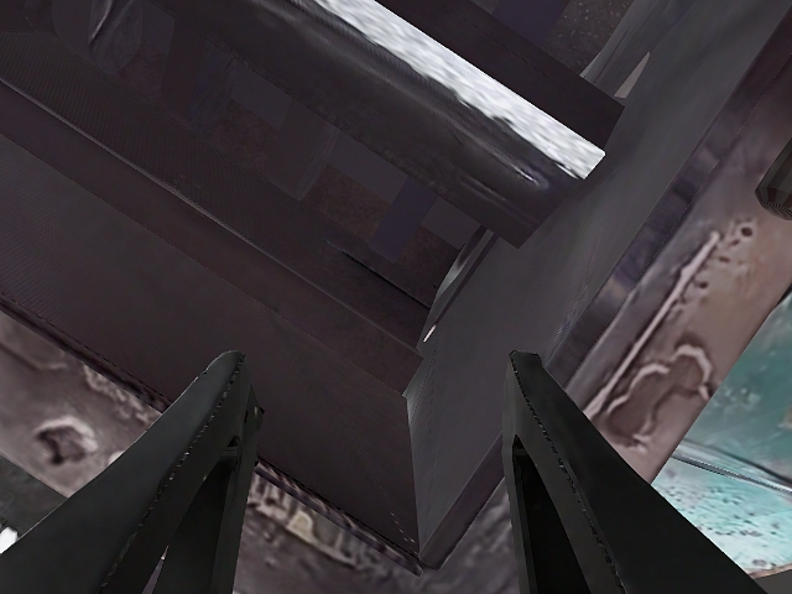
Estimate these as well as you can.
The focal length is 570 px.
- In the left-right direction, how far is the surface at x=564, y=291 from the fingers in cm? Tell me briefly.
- About 8.2 centimeters to the right.
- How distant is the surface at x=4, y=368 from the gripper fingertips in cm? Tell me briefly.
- Something like 17.8 centimeters.
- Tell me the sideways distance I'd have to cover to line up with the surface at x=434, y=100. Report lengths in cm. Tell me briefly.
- Roughly 2.6 centimeters to the right.
